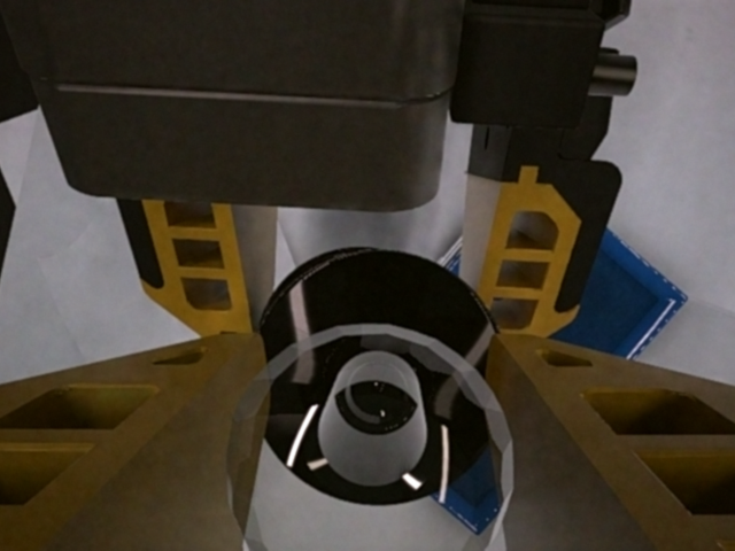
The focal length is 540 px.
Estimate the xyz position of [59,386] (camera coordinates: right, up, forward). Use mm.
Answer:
(-32, -11, 58)

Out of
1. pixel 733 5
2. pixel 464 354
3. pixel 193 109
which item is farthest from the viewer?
pixel 733 5

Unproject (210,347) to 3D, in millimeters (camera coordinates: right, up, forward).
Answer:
(-20, -9, 70)

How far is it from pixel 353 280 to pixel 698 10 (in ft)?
0.722

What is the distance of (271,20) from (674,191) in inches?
9.25

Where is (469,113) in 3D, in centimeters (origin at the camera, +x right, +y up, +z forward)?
(1.1, 1.8, 5.9)

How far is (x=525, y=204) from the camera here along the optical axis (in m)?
0.116

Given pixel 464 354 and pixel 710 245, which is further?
pixel 710 245

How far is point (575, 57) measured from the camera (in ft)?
0.179

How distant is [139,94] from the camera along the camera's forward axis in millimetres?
50

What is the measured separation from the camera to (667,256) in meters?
0.233

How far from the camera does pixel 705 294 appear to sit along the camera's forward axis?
23.3 centimetres

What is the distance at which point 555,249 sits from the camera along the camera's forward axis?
0.399 feet

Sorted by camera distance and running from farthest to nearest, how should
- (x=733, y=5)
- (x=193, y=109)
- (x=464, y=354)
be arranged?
(x=733, y=5), (x=464, y=354), (x=193, y=109)

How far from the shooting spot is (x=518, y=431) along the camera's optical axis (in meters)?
0.063

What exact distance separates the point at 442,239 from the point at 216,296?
11.7 cm

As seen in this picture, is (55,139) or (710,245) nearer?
(55,139)

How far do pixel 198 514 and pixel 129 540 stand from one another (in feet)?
0.047

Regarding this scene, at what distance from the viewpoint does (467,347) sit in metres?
0.107

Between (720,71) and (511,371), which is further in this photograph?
(720,71)

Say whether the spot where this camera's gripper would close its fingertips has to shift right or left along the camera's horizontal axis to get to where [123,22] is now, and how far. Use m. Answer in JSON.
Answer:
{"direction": "left", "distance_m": 0.021}

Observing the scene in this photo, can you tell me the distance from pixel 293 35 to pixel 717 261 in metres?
0.246

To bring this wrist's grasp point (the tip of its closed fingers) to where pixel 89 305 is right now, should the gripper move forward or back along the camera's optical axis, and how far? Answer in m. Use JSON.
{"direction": "forward", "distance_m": 0.167}

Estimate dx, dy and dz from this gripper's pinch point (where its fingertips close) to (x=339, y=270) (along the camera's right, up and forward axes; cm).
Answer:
(-0.6, 1.4, 2.8)

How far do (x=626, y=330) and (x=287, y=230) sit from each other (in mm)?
150

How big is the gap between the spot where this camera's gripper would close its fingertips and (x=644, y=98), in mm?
212

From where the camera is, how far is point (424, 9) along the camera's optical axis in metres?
0.044
